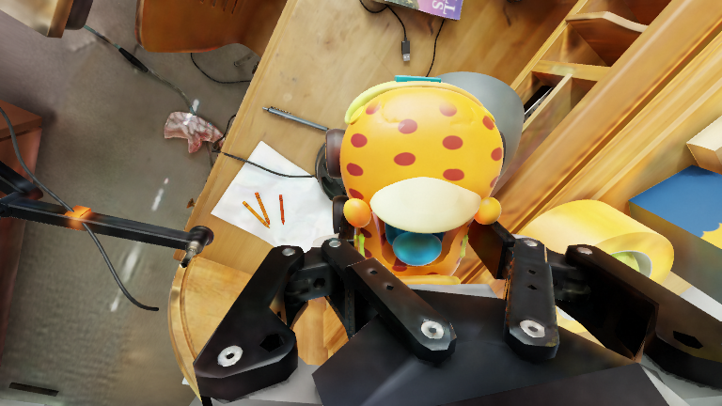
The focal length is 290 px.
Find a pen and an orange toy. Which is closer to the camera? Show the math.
Pen: at (277, 113), depth ≈ 56.9 cm
Orange toy: at (428, 143), depth ≈ 12.5 cm
Depths: 12.5 < 56.9
Answer: orange toy
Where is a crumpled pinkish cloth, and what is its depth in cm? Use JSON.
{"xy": [193, 125], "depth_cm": 121.6}
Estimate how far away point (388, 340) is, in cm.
7.7
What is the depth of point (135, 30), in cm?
45.1
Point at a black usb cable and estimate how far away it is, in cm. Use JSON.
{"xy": [405, 53], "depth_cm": 54.6}
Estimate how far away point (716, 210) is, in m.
0.211
